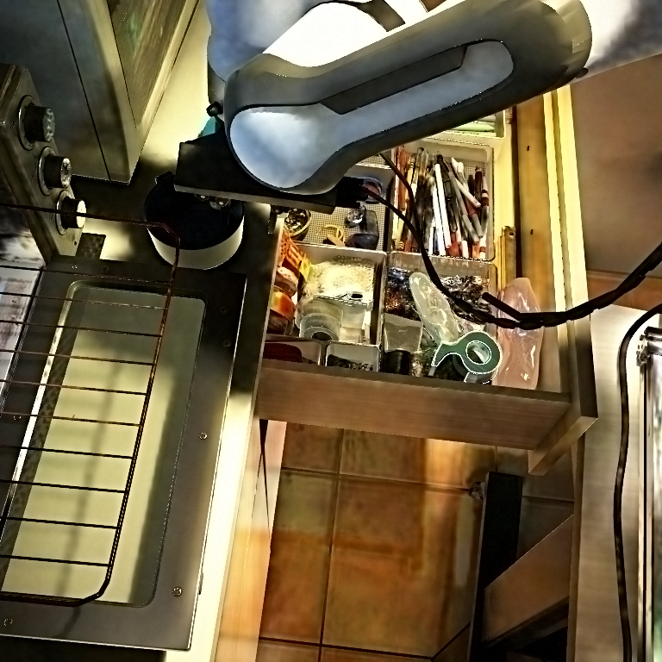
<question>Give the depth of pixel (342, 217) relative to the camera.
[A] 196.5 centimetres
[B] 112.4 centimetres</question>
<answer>B</answer>
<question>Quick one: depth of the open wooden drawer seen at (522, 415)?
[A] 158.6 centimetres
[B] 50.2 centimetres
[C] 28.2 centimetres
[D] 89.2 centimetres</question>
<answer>D</answer>
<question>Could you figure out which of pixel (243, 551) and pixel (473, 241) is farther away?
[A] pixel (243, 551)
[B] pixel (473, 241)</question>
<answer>B</answer>
